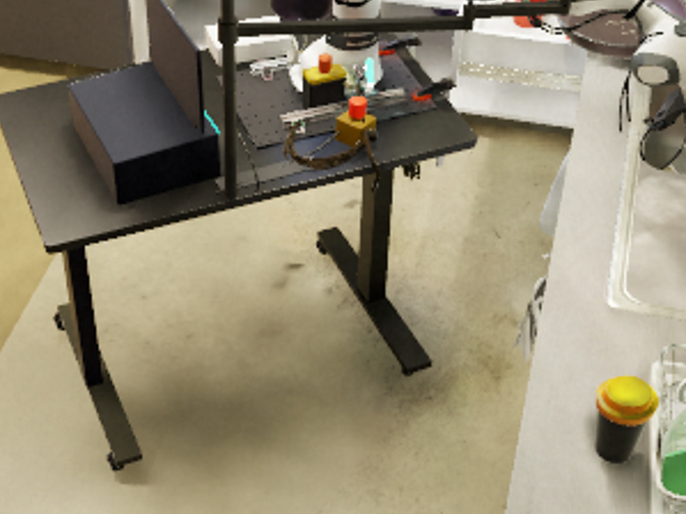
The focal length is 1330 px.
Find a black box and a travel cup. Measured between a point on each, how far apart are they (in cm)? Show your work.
Black box: at (118, 120), depth ≈ 302.2 cm
Travel cup: at (625, 393), depth ≈ 216.6 cm
Gap across the image ≈ 101.5 cm
Depth gap = 302.2 − 216.6 = 85.6 cm
Total distance = √(gap across the image² + depth gap²) = √(101.5² + 85.6²) = 132.8 cm
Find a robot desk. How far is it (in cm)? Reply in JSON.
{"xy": [49, 150], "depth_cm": 314.6}
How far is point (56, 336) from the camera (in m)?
3.834
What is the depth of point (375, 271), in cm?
367.3
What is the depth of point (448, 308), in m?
3.839
